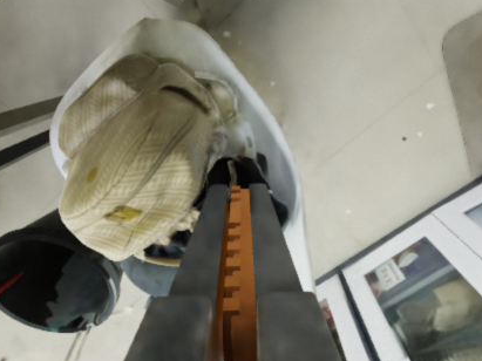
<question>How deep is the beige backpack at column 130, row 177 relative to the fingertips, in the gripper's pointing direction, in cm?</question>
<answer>28.3 cm</answer>
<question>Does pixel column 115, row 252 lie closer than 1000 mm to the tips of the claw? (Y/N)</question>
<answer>Y</answer>
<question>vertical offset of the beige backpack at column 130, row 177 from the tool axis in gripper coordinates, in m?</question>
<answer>0.108 m down</answer>
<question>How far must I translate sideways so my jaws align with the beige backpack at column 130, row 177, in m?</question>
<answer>0.140 m to the left</answer>
